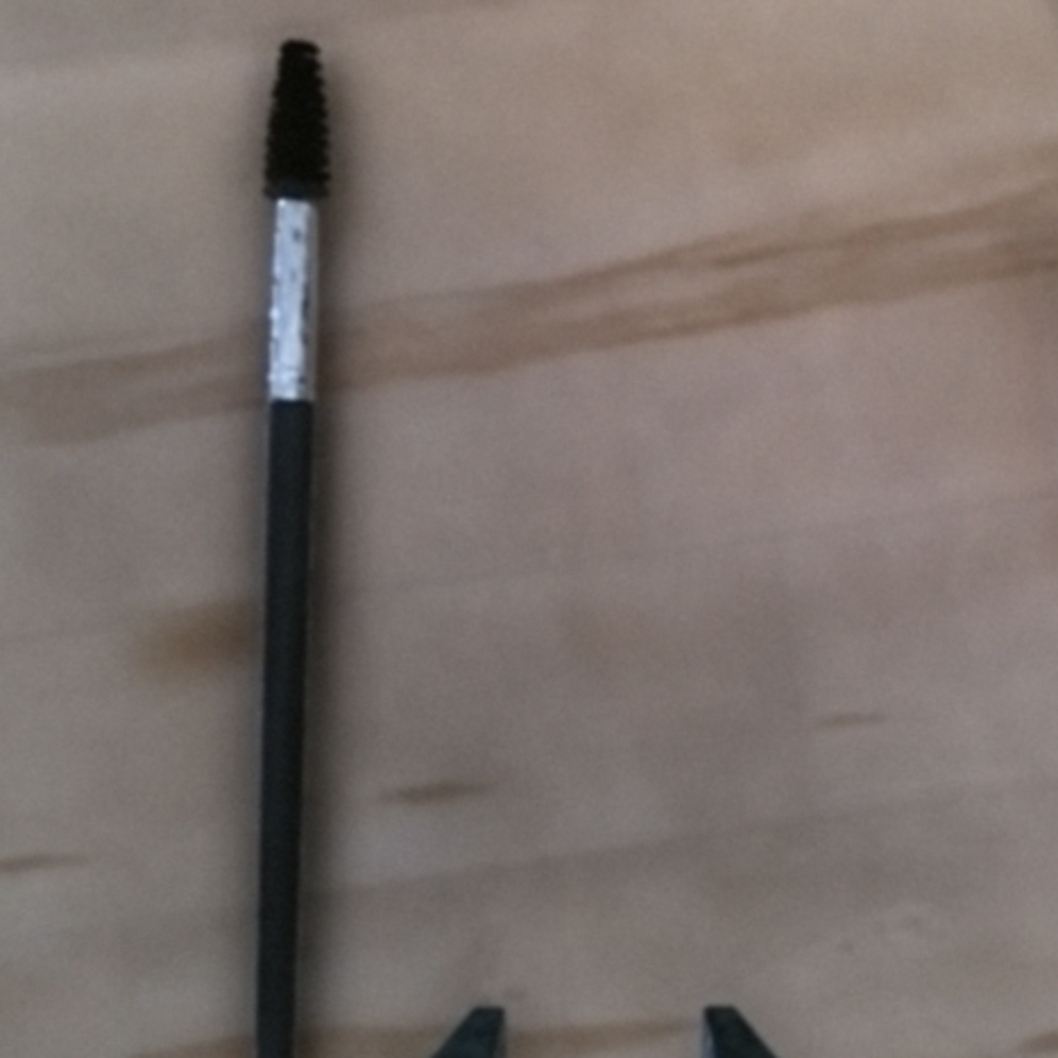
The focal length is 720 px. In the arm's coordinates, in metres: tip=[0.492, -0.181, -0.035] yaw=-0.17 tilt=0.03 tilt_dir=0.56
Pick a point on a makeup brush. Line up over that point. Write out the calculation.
Makeup brush: at (293, 420)
Where the gripper would land: (602, 949)
Gap right in the image ≈ -0.044 m
Gap up in the image ≈ 0.081 m
Image right, in the arm's axes = (cos(yaw), sin(yaw)) = (cos(-0.17), sin(-0.17)) = (0.986, -0.169)
Image up, in the arm's axes = (-sin(yaw), cos(yaw)) = (0.169, 0.986)
Move = gap right * image right + gap up * image up = -0.044 * (0.986, -0.169) + 0.081 * (0.169, 0.986) = (-0.030, 0.087) m
Goal = tip + move = (0.492, -0.181) + (-0.030, 0.087) = (0.462, -0.094) m
Distance to move = sqrt((-0.030)^2 + 0.087^2) = 0.092 m
Lined up before the move (within 0.02 m)? 0.092 >= 0.02, so no
